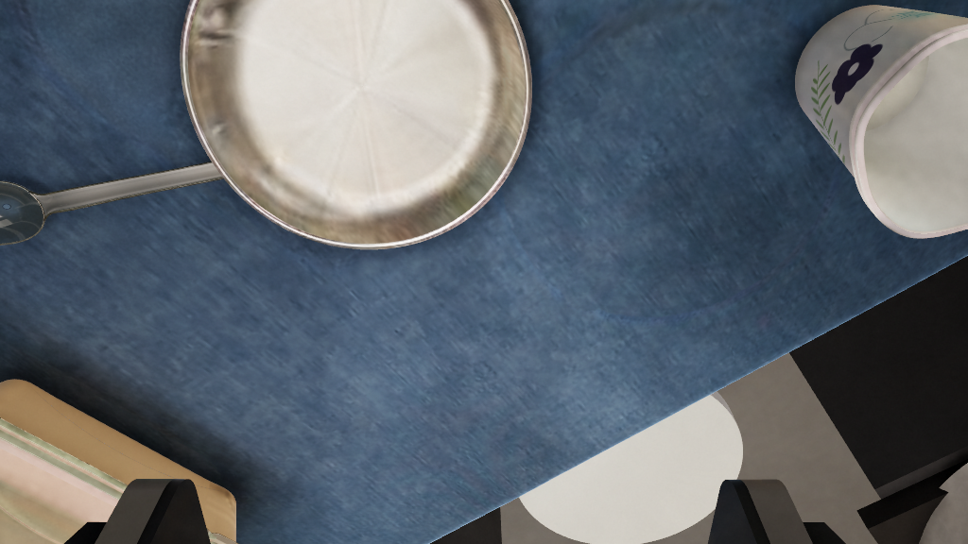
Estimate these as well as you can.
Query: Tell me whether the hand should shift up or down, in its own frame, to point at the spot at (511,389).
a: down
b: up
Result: a
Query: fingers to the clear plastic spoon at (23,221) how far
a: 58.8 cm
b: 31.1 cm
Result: b
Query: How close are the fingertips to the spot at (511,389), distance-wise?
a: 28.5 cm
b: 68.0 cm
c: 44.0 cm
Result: a
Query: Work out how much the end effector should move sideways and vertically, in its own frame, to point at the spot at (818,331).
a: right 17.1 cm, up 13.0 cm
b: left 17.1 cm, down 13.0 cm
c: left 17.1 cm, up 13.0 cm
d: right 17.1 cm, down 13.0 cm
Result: d
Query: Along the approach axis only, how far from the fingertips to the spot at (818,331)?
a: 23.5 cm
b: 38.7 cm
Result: a
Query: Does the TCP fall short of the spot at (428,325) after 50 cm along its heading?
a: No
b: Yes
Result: a
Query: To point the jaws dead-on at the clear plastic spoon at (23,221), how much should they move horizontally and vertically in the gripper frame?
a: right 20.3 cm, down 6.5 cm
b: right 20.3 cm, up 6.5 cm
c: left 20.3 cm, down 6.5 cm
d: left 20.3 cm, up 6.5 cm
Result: c
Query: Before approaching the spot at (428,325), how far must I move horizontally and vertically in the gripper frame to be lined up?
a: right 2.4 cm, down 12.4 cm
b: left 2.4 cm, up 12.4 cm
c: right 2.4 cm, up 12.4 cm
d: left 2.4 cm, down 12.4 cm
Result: d
